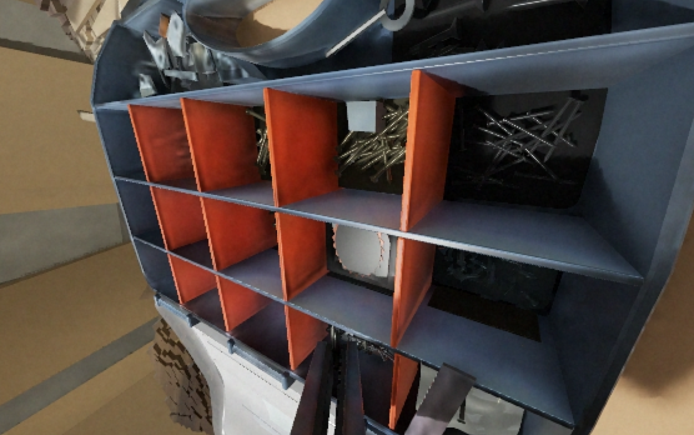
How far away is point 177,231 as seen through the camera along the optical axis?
0.617ft

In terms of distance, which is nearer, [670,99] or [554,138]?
[670,99]

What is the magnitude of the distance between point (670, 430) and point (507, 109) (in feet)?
0.498

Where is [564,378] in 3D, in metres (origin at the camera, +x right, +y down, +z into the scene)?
(0.075, 0.055, 0.080)

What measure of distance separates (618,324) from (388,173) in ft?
0.303

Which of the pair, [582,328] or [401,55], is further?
[401,55]

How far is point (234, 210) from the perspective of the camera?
15.9 centimetres

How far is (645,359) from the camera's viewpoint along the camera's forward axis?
9.6cm

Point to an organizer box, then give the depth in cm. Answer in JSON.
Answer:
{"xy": [250, 301], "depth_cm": 17.9}

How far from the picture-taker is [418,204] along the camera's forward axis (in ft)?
0.286

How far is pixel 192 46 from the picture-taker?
0.538ft

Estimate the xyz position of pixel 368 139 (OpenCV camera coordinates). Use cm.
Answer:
(1.1, -3.7, 12.3)

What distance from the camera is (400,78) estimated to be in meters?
0.077

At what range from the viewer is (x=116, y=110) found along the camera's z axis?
0.194 metres

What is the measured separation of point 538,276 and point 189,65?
0.819ft

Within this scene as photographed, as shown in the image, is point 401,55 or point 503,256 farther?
point 401,55

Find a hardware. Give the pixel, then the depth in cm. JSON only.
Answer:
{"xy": [496, 164], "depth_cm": 10.4}

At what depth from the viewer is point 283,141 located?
0.108 m

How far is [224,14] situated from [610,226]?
21.4cm
